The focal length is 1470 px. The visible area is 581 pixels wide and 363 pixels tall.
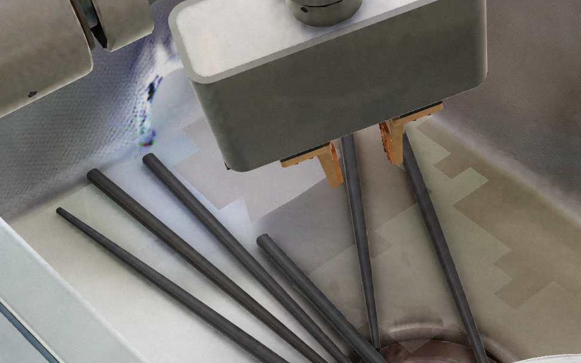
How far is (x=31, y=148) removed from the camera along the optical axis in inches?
33.97

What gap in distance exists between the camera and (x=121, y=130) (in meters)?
0.906

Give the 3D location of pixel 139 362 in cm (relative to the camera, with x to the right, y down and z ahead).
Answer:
(-5.5, 6.5, 53.1)

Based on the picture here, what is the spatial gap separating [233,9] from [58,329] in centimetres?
19.7

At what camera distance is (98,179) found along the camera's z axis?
886mm

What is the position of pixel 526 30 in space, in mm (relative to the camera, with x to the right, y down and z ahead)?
(135, -86, 840)

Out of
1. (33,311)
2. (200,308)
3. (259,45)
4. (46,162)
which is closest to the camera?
(33,311)

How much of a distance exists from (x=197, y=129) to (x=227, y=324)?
6.63 inches

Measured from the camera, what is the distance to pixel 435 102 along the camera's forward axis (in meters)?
0.743

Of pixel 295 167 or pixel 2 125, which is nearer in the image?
pixel 2 125

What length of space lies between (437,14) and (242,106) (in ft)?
0.324

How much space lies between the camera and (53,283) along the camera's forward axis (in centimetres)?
55.9

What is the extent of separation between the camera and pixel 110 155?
90.8 centimetres

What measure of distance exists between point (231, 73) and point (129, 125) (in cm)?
26.1

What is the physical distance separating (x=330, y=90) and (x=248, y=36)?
52 millimetres

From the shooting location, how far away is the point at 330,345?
79.3 cm

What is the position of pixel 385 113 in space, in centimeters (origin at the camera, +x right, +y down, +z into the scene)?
(4.7, -3.4, 72.8)

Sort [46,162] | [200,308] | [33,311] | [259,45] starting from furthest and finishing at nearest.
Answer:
1. [46,162]
2. [200,308]
3. [259,45]
4. [33,311]

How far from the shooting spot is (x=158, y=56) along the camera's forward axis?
2.939 feet

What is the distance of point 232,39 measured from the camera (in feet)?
2.190

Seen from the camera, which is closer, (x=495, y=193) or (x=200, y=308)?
(x=200, y=308)

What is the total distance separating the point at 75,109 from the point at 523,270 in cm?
27.8

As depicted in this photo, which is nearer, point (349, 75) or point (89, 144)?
point (349, 75)
